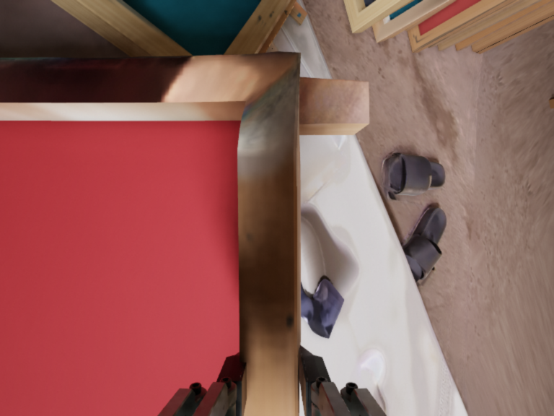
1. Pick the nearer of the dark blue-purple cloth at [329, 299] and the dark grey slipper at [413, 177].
the dark blue-purple cloth
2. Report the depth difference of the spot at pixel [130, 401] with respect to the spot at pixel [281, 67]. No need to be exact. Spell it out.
four centimetres
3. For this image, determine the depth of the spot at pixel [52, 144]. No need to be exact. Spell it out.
twenty centimetres
